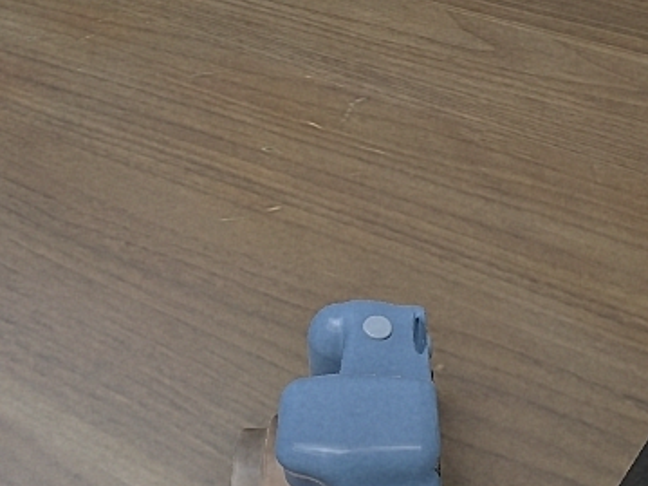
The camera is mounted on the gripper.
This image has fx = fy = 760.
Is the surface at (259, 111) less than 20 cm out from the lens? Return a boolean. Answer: false
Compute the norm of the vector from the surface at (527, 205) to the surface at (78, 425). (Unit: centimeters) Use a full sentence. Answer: The direct distance between the surface at (527, 205) and the surface at (78, 425) works out to 17.9 cm.
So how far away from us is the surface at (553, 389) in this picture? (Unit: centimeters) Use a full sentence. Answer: The surface at (553, 389) appears at a camera distance of 23.4 cm.
